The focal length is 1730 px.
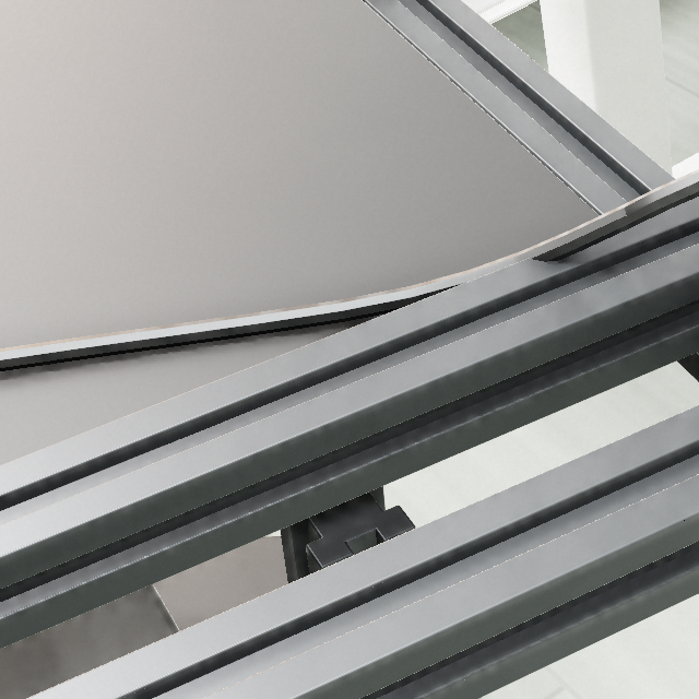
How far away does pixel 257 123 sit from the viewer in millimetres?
576

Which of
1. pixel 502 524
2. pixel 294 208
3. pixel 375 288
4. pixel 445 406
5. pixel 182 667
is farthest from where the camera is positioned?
pixel 294 208

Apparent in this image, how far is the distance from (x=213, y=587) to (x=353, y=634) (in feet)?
2.825

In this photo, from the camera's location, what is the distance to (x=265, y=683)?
14.54 inches

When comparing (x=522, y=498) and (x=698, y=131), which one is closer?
(x=522, y=498)

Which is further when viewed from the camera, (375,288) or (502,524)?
(375,288)

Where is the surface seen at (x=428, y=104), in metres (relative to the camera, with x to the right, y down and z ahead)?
(0.026, -0.082, 0.577)

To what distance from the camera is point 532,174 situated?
54.2 cm

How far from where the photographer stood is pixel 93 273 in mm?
522

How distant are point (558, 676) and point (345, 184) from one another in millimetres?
854

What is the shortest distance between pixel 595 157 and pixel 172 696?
10.38 inches

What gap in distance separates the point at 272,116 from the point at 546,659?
0.243 m

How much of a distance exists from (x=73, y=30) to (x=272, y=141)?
11.1 cm

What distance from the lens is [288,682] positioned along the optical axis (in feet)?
1.211

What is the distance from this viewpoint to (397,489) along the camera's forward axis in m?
1.509

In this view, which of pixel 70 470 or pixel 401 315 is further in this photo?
pixel 401 315

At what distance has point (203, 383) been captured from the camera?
18.89 inches

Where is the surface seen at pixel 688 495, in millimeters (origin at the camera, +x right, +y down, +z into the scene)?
(79, 34, 401)

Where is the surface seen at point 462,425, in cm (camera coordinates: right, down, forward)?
(3.0, 2.0, 45.3)

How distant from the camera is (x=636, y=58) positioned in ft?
5.002

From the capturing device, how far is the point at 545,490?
0.406 m

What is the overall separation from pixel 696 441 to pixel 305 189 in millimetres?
179

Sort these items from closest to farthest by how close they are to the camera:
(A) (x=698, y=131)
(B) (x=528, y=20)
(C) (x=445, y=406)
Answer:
1. (C) (x=445, y=406)
2. (A) (x=698, y=131)
3. (B) (x=528, y=20)
